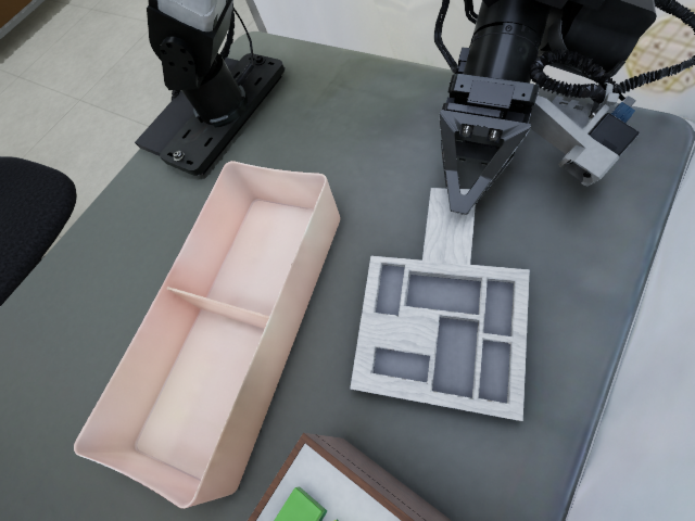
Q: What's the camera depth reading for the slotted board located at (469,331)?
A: 0.325 m
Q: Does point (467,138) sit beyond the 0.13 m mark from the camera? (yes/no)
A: Yes
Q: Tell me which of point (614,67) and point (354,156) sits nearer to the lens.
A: Point (614,67)
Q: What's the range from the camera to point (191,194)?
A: 0.480 m
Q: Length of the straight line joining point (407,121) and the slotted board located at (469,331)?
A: 0.261 m
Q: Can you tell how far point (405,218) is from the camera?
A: 0.400 m
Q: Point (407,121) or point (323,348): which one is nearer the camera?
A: Point (323,348)
